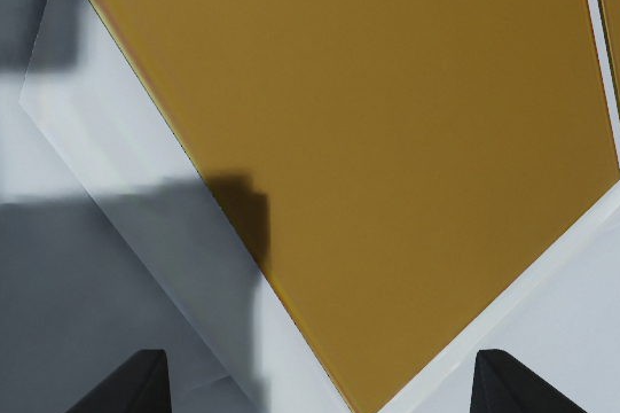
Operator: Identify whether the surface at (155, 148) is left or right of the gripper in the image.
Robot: Left.
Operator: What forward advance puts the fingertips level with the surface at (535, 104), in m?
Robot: 0.129 m.
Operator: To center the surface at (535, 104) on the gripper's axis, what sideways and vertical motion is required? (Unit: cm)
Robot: 6.4 cm right, 1.6 cm down.
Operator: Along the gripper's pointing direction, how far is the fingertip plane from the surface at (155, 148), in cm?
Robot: 7.0 cm.
